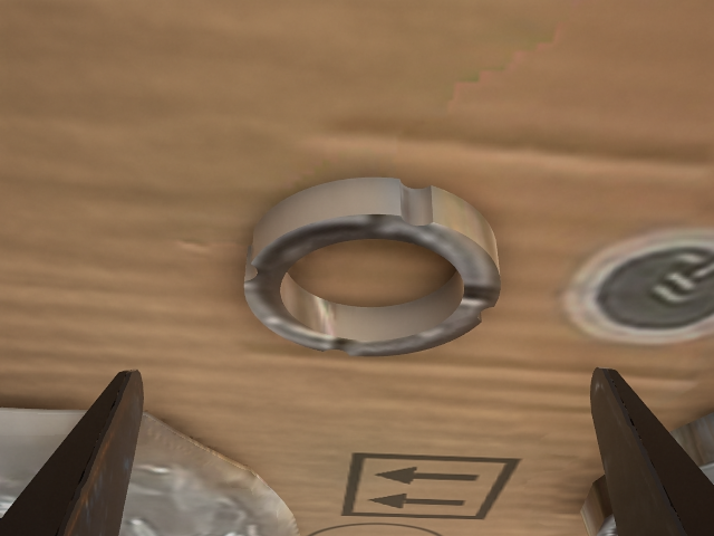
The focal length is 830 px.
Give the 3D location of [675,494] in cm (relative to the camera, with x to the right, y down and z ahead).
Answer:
(3.4, 2.4, 8.9)

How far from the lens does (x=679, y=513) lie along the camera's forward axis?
0.086 metres

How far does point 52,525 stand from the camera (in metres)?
0.085

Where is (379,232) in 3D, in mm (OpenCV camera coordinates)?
(3, -5, 114)

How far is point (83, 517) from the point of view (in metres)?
0.090

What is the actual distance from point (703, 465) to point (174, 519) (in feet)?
0.416

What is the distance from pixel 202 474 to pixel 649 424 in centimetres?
11.8

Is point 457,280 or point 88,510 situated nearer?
point 88,510

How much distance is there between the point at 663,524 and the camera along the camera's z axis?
0.088 m

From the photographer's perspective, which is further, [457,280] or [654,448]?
[457,280]

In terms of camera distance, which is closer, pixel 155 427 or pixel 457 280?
pixel 457 280

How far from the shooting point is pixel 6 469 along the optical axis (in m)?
0.180

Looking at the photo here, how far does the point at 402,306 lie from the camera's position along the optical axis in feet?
0.459

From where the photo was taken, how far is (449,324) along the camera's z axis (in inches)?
5.23

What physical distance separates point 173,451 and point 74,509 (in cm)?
9.4

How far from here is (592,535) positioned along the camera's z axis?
8.47 inches
